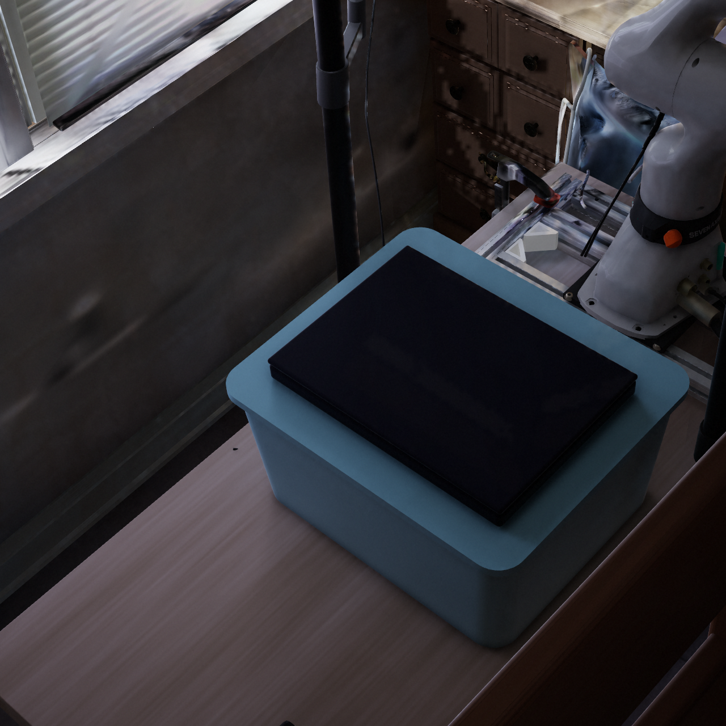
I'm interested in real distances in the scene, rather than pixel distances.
A straight line from point (x=93, y=551) to point (x=594, y=486) would be 1.43 m long.
The camera depth at point (x=379, y=276) is 1.86 m.
As far as I can tell, point (x=93, y=551) is 2.83 m from the camera.
Point (x=476, y=264) has a depth from the camera of 1.91 m.
The range from the camera to point (x=594, y=486) is 1.65 m.
As far as I can tell, point (x=331, y=323) is 1.81 m from the camera.
distance from point (x=379, y=276) to point (x=476, y=264) is roughly 0.14 m
In camera coordinates, point (x=341, y=310) has a depth of 1.82 m.
